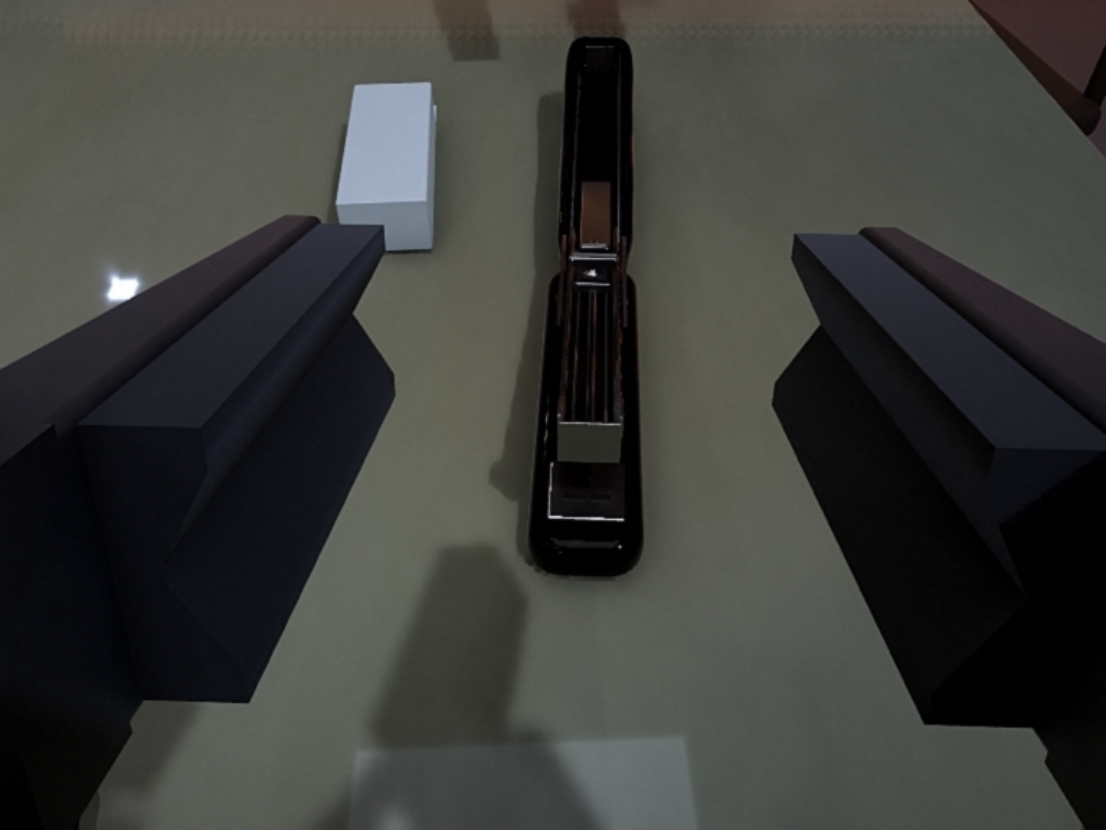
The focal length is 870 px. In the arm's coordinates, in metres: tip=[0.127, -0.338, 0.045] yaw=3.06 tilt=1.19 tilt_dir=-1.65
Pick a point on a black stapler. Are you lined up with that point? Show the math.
Black stapler: pixel (594, 519)
Where the gripper would land, going straight down: (570, 708)
Offset right in the image ~ 0.005 m
Offset up in the image ~ 0.043 m
Image right, in the arm's axes = (cos(yaw), sin(yaw)) = (cos(3.06), sin(3.06)) = (-0.997, 0.082)
Image up, in the arm's axes = (-sin(yaw), cos(yaw)) = (-0.082, -0.997)
Move = offset right * image right + offset up * image up = 0.005 * (-0.997, 0.082) + 0.043 * (-0.082, -0.997) = (-0.009, -0.042) m
Goal = tip + move = (0.127, -0.338) + (-0.009, -0.042) = (0.118, -0.380) m
Distance to move = sqrt((-0.009)**2 + (-0.042)**2) = 0.043 m
Lined up (within 0.02 m)? 0.043 >= 0.02, so no
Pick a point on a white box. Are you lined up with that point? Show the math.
White box: pixel (403, 196)
Where the gripper would land, going straight down: (570, 708)
Offset right in the image ~ -0.058 m
Offset up in the image ~ 0.163 m
Image right, in the arm's axes = (cos(yaw), sin(yaw)) = (cos(3.06), sin(3.06)) = (-0.997, 0.082)
Image up, in the arm's axes = (-sin(yaw), cos(yaw)) = (-0.082, -0.997)
Move = offset right * image right + offset up * image up = -0.058 * (-0.997, 0.082) + 0.163 * (-0.082, -0.997) = (0.044, -0.167) m
Goal = tip + move = (0.127, -0.338) + (0.044, -0.167) = (0.171, -0.505) m
Distance to move = sqrt(0.044**2 + (-0.167)**2) = 0.173 m
Lined up (within 0.02 m)? 0.173 >= 0.02, so no
